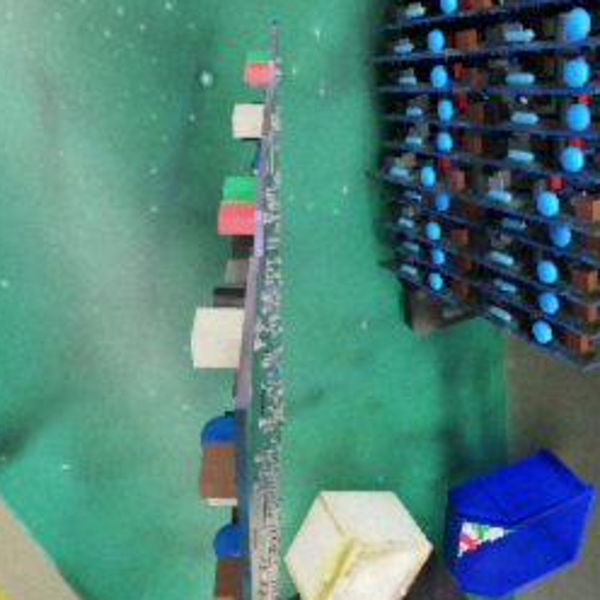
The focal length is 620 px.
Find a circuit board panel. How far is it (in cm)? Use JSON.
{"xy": [247, 335], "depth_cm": 9.3}
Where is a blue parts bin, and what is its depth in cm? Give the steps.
Position in the image: (497, 564)
Opposite edges: (493, 469), (543, 577)
Span in pixels = √((543 − 493)² + (577 − 469)²) = 119 px
Actual span ≈ 12.1 cm
Depth = focal length × actual span / span in pixels = 620 × 12.1 / 119 = 63.0 cm
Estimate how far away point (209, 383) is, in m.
0.41
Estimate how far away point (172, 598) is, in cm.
49.6
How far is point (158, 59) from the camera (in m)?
0.31
